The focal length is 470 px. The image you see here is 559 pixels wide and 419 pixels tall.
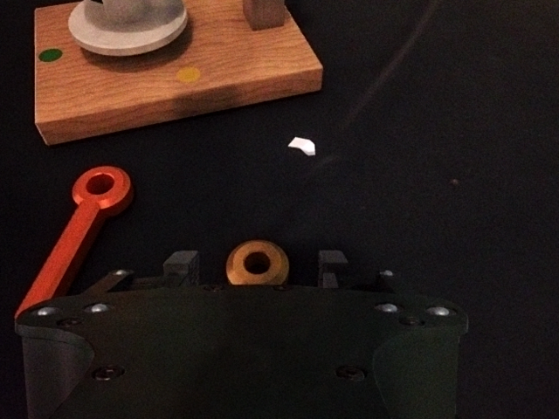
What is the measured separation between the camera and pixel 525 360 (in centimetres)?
17.8

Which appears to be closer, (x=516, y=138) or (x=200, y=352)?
(x=200, y=352)

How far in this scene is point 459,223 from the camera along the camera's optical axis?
217 mm

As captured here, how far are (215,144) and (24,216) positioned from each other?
0.097 m

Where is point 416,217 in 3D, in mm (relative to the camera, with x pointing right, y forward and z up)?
(63, 219, -4)

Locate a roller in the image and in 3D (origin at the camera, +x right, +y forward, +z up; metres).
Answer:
(252, 250), at (-0.011, 0.192, -0.017)

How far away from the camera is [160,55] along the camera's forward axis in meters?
0.265

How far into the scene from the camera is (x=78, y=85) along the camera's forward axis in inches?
9.80

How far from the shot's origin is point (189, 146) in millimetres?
247

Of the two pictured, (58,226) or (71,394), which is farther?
(58,226)

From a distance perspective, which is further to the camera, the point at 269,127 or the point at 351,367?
the point at 269,127

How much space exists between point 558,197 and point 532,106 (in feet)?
0.222

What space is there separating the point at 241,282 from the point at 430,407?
10.5cm

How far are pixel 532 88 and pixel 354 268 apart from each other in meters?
0.169

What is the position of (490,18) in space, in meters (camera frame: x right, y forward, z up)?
(0.143, 0.321, 0.130)

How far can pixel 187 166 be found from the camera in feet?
0.783

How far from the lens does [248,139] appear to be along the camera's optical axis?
0.823 ft

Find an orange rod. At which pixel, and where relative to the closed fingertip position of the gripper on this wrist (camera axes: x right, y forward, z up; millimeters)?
[79, 225], offset (-77, 37, 17)

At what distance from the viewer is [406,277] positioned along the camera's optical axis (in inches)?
7.87
